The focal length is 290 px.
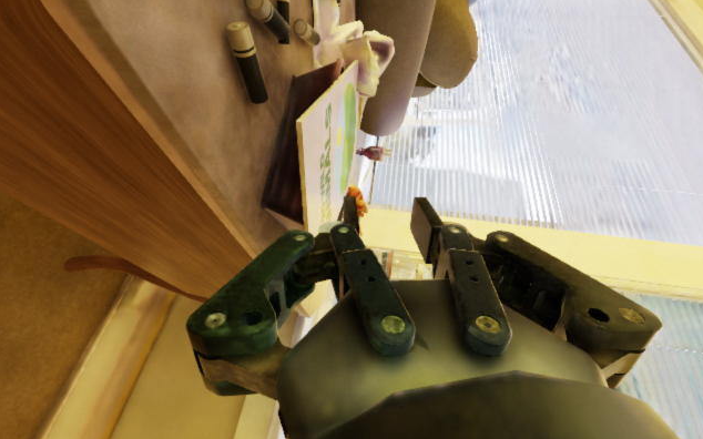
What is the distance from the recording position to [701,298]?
0.741 meters

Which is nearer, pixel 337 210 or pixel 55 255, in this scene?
pixel 337 210

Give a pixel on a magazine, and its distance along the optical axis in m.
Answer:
[328, 152], 0.259 m

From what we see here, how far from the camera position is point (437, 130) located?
111.2cm

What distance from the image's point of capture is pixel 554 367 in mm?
73

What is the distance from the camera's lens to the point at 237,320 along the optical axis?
0.080m

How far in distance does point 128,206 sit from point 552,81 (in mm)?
1518

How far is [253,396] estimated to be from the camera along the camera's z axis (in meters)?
0.657

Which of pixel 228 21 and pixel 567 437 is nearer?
pixel 567 437

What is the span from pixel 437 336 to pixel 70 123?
226 millimetres

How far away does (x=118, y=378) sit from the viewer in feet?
2.283

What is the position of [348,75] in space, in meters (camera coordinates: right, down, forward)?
(-0.003, -0.146, 0.299)

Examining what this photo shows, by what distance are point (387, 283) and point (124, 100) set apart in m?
0.147

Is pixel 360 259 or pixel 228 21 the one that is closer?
pixel 360 259

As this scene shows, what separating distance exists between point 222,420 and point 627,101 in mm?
1708

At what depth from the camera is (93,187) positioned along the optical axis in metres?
0.235

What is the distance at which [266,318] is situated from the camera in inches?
3.20

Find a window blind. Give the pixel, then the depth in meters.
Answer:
[631, 52], 1.302 meters

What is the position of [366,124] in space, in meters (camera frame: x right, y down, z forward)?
(0.044, -0.277, 0.857)
